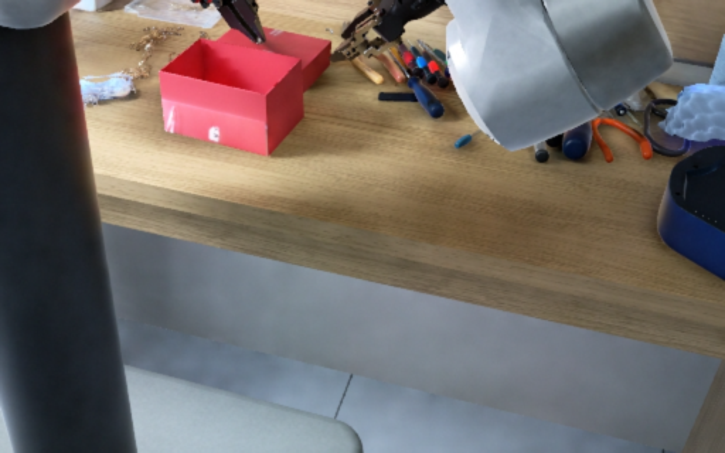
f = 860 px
depth of the pliers at pixel (401, 77) ... 107.3 cm
Euclidean distance the pliers at pixel (401, 77) to the spot at pixel (60, 388) ... 54.1 cm
the spot at pixel (470, 29) distance from lens ... 46.6 cm
the long navy handled screwdriver at pixel (426, 94) camera distance ... 101.8 cm
depth of the spot at pixel (2, 440) ... 121.1 cm
the blue banded precision screwdriver at pixel (424, 62) vs the spot at pixel (60, 388) closest ... the spot at pixel (60, 388)
range the open red box at pixel (211, 95) to the blue banded precision screwdriver at pixel (424, 62) ... 32.0 cm
the open red box at pixel (211, 95) distance to camera ... 90.1 cm
